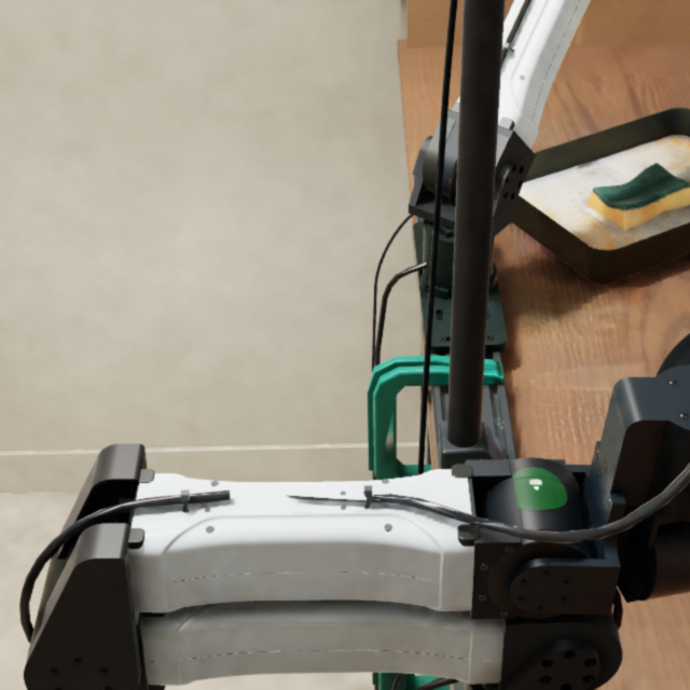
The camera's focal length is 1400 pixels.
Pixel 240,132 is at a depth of 1.82 metres.
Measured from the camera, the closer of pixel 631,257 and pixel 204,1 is pixel 631,257.
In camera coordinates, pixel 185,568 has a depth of 0.73 metres.
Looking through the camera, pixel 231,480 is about 2.17 metres away.
